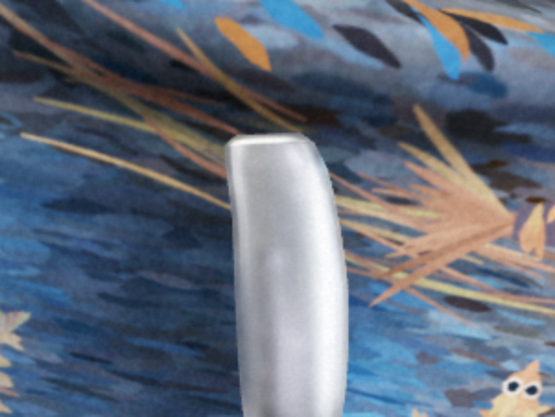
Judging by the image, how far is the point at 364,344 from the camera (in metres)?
0.142

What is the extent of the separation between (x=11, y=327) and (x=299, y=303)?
112mm

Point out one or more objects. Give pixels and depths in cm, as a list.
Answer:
- knife (292, 357): 9.4 cm

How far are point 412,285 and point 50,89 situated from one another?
135 millimetres

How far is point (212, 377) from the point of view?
0.141 m

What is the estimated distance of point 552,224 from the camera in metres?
0.139

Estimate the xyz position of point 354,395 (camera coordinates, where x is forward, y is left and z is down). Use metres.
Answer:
(0.146, -0.029, 0.073)

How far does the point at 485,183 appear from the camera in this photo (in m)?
0.134

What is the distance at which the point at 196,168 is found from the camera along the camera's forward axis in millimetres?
129

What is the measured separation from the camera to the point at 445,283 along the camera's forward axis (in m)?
0.140

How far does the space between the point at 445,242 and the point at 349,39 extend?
75mm

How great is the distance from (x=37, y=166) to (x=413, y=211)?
126mm

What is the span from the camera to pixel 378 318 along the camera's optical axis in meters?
0.141

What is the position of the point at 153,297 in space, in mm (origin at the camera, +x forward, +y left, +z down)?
(135, 44, 32)

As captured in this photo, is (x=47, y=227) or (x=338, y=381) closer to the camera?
(x=338, y=381)

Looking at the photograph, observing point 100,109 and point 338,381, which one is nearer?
point 338,381

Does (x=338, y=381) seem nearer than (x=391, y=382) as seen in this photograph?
Yes

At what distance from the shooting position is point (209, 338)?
13.9 centimetres
